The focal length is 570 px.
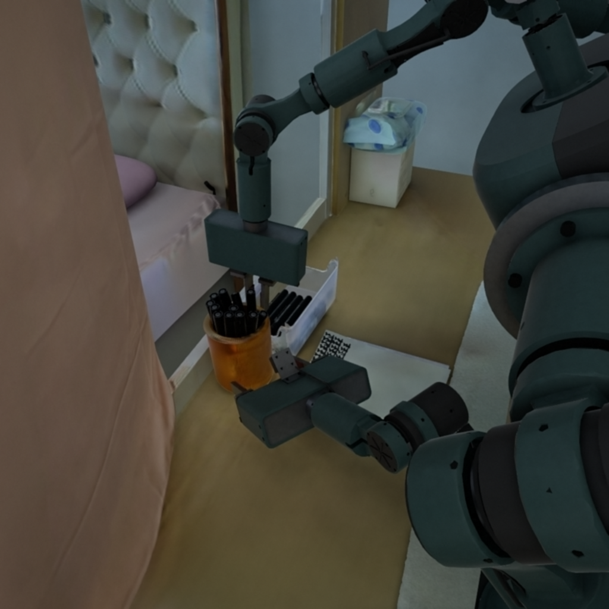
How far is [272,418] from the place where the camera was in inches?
26.12

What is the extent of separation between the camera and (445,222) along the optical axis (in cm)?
129.0

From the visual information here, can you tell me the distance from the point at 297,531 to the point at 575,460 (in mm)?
500

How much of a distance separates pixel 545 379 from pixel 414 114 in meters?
1.05

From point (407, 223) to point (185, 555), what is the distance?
0.86m

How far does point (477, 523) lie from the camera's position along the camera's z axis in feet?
1.17

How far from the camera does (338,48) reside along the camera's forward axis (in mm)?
1088

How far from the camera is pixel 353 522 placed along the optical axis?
709 millimetres

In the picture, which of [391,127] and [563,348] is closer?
[563,348]

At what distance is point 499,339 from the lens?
0.97 meters

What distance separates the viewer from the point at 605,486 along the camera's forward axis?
0.840 ft

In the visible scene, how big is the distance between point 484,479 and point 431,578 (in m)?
0.42

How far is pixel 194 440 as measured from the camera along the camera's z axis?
808 millimetres

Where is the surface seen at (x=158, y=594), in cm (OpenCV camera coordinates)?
(-16.3, 32.4, 64.0)

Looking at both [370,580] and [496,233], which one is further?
[370,580]

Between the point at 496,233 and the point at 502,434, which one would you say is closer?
the point at 502,434

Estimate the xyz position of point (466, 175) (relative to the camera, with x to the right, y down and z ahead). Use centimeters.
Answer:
(41.8, -33.2, 147.7)
